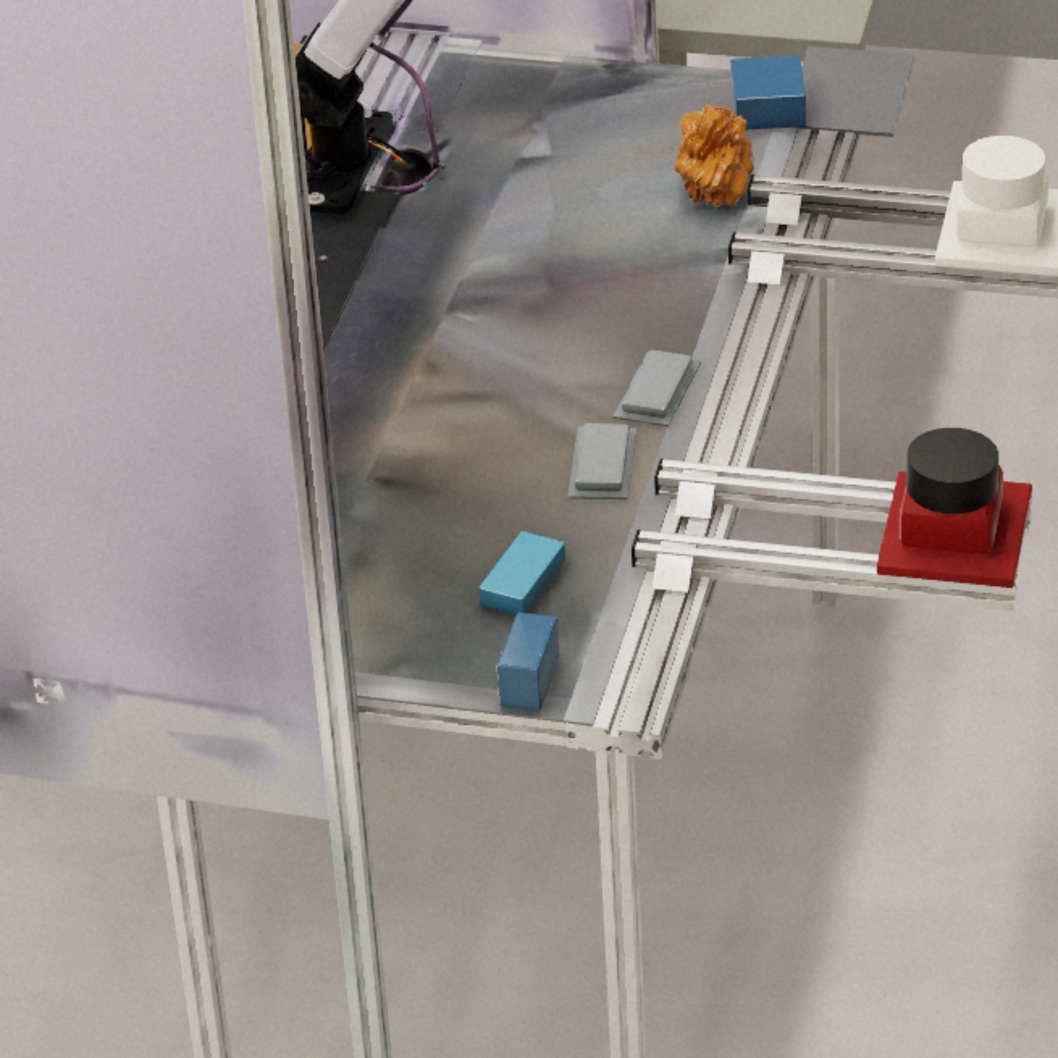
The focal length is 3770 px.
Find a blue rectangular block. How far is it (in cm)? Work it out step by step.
Location: (522, 685)
Endpoints: (522, 708), (534, 613)
Span in the image = sqrt((534 - 522)^2 + (708 - 613)^2) = 96 px
Physical span ≈ 9.2 cm
Depth = focal length * physical span / span in the image = 3770 * 9.2 / 96 = 361.3 cm
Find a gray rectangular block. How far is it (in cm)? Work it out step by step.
Location: (593, 467)
Endpoints: (573, 458), (631, 465)
Span in the image = sqrt((631 - 573)^2 + (465 - 458)^2) = 58 px
Physical span ≈ 6.0 cm
Depth = focal length * physical span / span in the image = 3770 * 6.0 / 58 = 390.0 cm
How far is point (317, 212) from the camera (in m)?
4.17
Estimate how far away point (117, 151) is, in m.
3.16
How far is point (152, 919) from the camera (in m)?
4.38
